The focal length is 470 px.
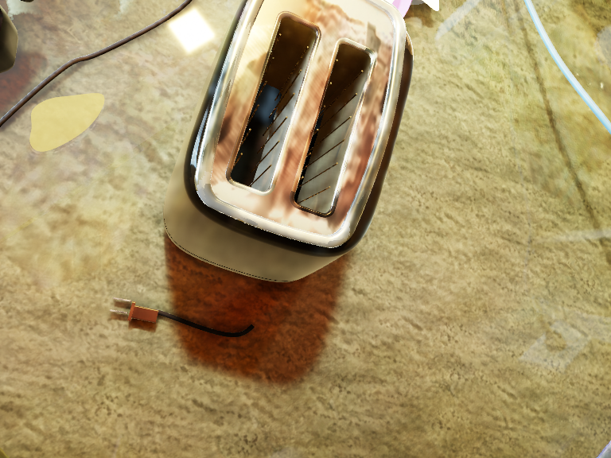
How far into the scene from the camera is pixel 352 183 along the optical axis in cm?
36.4

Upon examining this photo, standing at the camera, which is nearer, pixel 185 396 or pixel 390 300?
pixel 185 396

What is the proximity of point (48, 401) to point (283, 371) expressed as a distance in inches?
9.16

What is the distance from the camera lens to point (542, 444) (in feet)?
1.969

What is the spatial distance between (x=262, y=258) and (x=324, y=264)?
0.174ft

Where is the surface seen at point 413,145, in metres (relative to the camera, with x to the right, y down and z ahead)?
(0.134, -0.104, 0.590)

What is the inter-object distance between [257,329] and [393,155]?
0.265 m

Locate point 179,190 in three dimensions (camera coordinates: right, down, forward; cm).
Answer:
(-9.8, -3.0, 36.6)

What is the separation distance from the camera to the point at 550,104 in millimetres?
653

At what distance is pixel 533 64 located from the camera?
0.652 m

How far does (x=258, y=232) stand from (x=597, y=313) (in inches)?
21.08

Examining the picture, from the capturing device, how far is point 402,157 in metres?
0.584

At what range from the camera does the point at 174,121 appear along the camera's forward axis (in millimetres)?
513

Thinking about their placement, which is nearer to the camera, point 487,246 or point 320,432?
point 320,432

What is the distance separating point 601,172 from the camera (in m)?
0.666

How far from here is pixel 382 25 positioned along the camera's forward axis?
1.261 ft

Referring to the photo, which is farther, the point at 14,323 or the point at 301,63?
the point at 14,323
